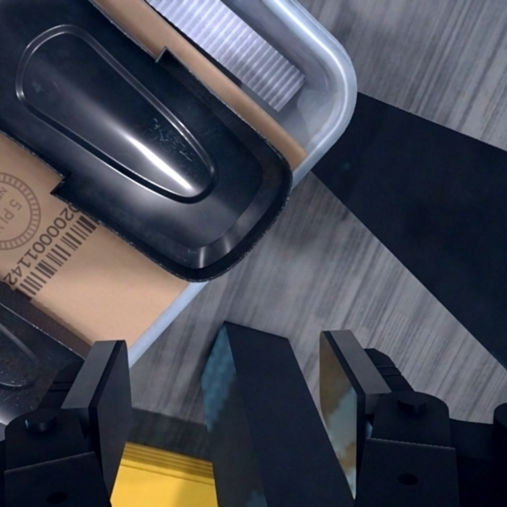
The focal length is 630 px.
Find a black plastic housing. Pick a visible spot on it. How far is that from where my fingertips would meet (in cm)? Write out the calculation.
Where the fingertips would meet: pixel (225, 380), depth ≈ 14.9 cm
Black plastic housing: pixel (123, 120), depth ≈ 52.5 cm
Forward = object depth - fingertip depth = 52.5 - 14.9 = 37.6 cm
Right of the fingertips ≈ -9.0 cm
Down from the fingertips ≈ -14.0 cm
Distance = √(forward² + right² + down²) = √(37.6² + (-9.0)² + (-14.0)²) = 41.1 cm
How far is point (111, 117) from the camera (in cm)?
52.3
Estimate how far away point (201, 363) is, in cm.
129.6
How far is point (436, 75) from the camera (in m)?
1.142
